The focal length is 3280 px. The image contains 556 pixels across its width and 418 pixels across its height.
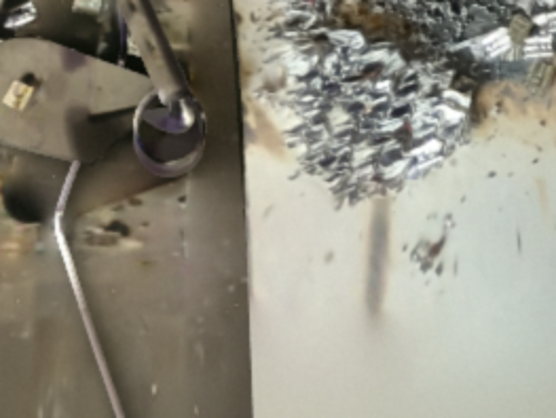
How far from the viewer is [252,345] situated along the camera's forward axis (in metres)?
2.009

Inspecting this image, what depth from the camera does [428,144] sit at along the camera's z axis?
2045 mm

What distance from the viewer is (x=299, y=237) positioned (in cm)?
203.1

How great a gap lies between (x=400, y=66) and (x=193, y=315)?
203mm

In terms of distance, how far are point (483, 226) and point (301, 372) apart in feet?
0.480

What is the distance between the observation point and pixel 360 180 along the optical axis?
2042 mm

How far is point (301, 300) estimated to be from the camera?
201.8 cm

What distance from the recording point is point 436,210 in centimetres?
203.8

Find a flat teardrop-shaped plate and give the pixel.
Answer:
(77,98)

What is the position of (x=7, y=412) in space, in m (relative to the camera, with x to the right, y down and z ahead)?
(-0.167, 0.126, 2.021)

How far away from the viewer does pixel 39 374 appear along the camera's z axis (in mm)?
2029

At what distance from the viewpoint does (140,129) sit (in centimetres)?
207.1

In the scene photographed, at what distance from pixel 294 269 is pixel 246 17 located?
0.168m

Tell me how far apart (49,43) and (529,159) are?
1.028 feet

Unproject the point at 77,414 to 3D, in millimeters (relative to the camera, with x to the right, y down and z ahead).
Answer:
(-124, 127, 2021)
